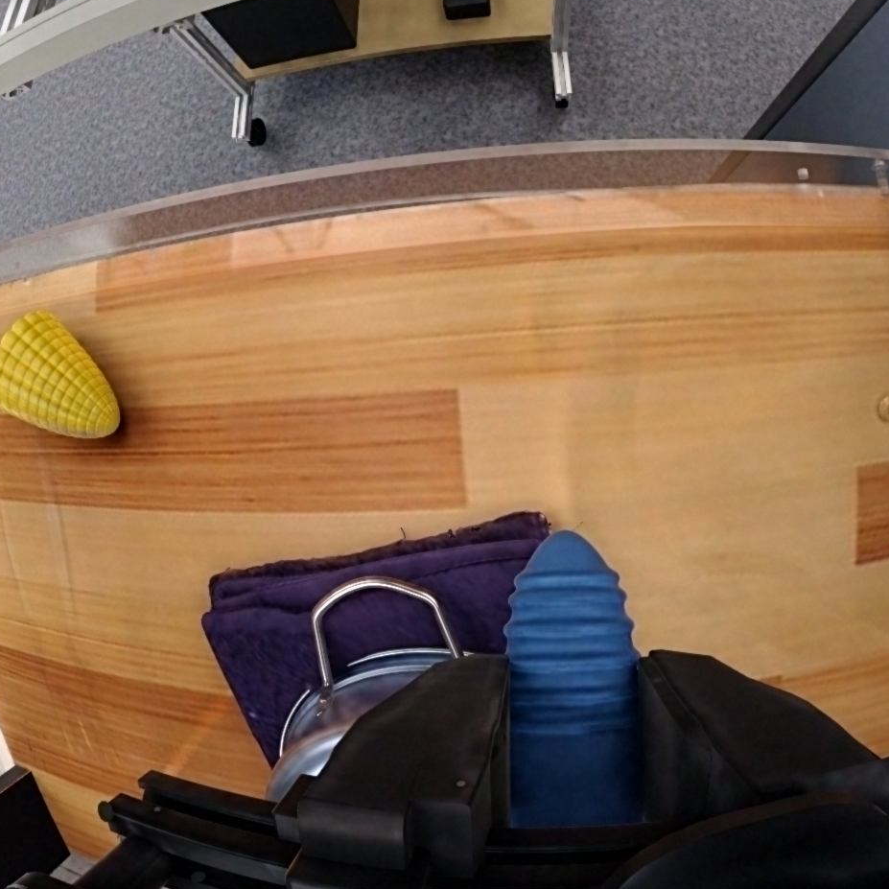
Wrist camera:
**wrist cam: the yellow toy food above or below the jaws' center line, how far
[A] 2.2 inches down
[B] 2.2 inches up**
B

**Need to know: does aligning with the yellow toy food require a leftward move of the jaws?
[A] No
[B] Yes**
B

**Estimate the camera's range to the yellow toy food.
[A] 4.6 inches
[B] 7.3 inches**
A

